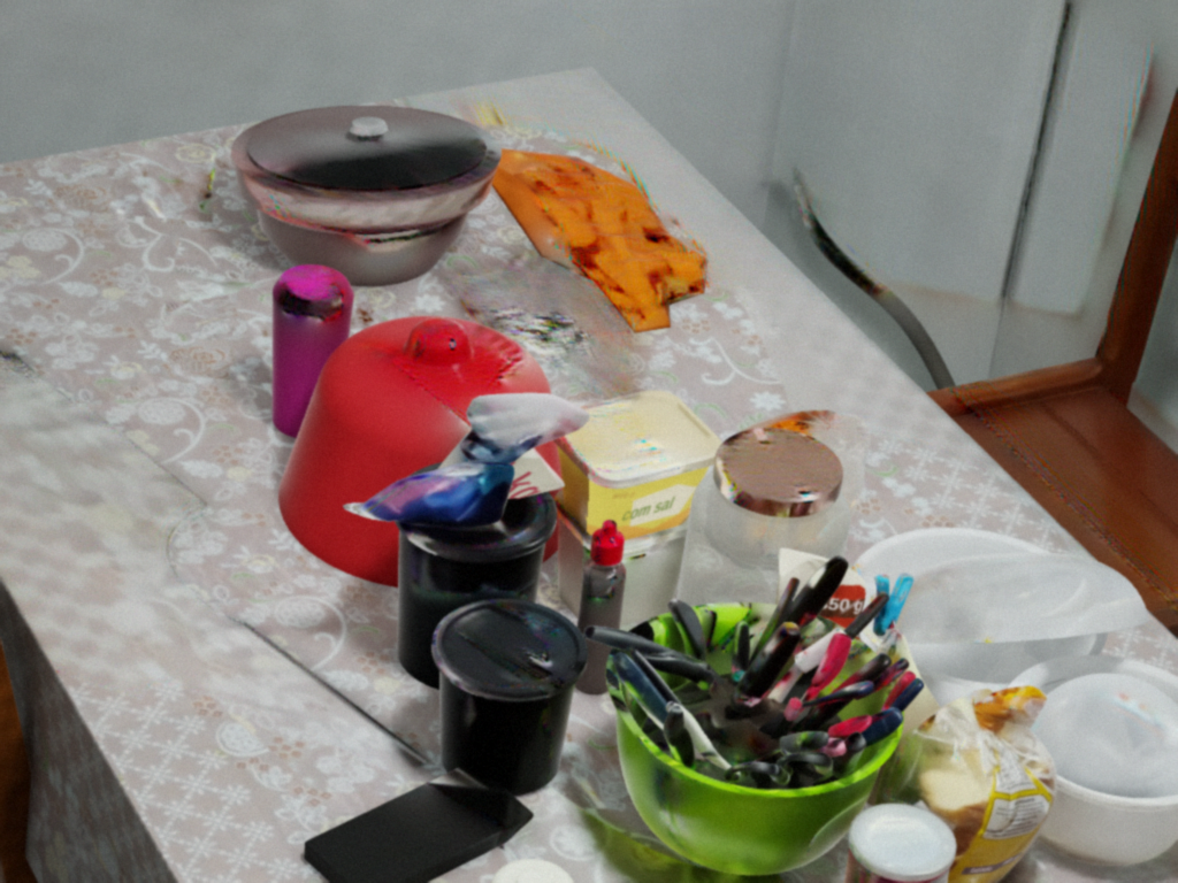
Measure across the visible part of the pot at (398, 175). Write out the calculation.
True span ≈ 23.6 cm
Edges: (241, 196), (487, 196)
Span in the image = 487 − 241 = 246 px
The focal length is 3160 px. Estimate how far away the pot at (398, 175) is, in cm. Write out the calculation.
Distance from the camera = focal length × true span ÷ span in the image = 3160 × 23.6 ÷ 246 = 303.2 cm
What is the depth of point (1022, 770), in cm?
236.3
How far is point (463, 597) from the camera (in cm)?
250.5
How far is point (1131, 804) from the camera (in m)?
2.393
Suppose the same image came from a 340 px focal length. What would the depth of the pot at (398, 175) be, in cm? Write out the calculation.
Distance from the camera = focal length × true span ÷ span in the image = 340 × 23.6 ÷ 246 = 32.6 cm
